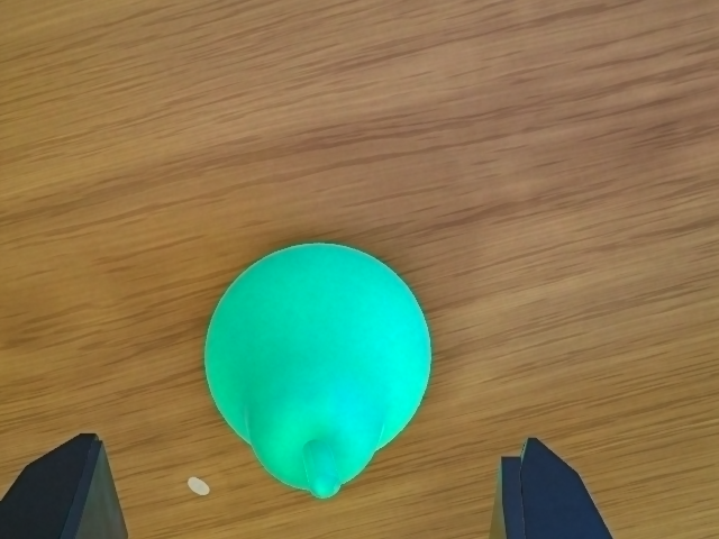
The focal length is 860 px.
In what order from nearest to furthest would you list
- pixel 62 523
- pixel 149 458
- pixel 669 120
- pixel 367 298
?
1. pixel 62 523
2. pixel 367 298
3. pixel 669 120
4. pixel 149 458

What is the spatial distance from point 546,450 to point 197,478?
0.319ft

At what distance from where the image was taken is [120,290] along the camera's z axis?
176 mm

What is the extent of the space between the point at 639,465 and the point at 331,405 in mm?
94

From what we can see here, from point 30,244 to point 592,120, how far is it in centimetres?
11.4

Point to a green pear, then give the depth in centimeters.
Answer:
(307,383), 13.0 centimeters

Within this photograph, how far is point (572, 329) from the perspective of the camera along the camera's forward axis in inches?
7.10

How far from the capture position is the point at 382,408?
0.14m

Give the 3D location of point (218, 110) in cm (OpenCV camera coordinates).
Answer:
(-2.7, -3.1, 16.6)

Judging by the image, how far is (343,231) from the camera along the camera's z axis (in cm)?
17.3

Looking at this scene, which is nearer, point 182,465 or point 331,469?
point 331,469

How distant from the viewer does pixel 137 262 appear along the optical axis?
0.17 m

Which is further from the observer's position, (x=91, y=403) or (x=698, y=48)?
(x=91, y=403)

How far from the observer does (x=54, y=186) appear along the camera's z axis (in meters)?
0.17

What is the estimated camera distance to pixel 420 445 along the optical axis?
0.19m

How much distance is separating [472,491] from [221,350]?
7.4 centimetres

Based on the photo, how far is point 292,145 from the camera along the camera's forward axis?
168mm

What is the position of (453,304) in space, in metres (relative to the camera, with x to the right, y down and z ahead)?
(0.019, 0.007, 0.178)
